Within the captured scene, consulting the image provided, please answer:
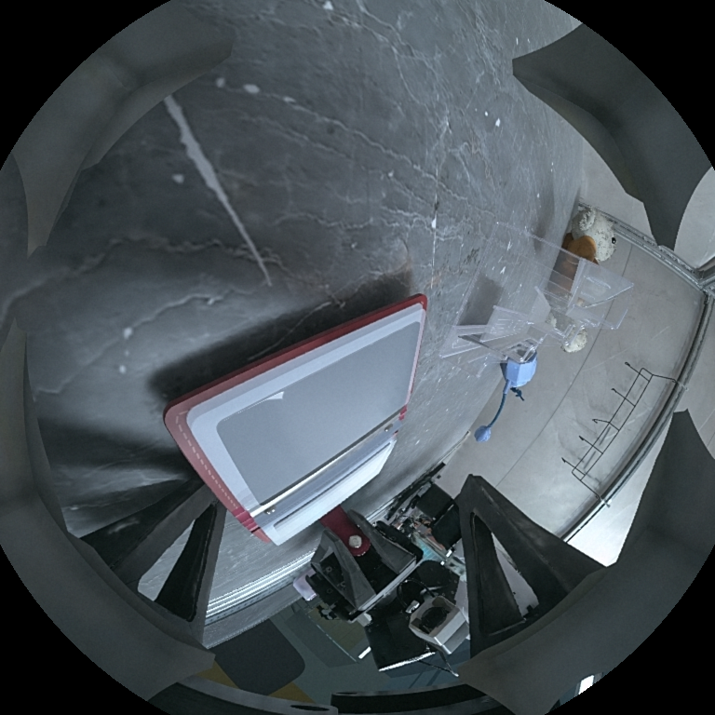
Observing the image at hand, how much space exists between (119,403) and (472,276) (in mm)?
189

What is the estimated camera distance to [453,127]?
0.265ft

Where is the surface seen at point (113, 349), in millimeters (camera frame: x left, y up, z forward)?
(56, 2, 47)

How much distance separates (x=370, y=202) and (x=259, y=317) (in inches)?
1.94

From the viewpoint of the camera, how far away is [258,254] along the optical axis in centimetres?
6.4

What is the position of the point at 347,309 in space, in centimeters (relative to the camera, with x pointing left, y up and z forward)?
(0.4, 1.7, 10.0)

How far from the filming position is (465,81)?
0.222ft

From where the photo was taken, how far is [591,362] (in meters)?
0.547

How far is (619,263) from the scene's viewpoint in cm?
47.2

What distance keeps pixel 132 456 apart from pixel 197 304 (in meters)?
0.053

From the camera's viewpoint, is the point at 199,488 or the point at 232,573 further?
the point at 232,573

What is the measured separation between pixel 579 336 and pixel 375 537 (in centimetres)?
53.5

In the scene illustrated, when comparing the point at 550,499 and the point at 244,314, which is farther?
the point at 550,499

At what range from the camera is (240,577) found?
17.7cm

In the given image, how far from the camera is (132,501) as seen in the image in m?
0.067

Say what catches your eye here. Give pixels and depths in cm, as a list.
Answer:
- clear acrylic rack (520,310): 14.9 cm
- red card holder (278,400): 7.6 cm

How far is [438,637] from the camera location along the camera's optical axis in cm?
11.7

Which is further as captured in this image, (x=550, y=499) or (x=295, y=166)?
(x=550, y=499)
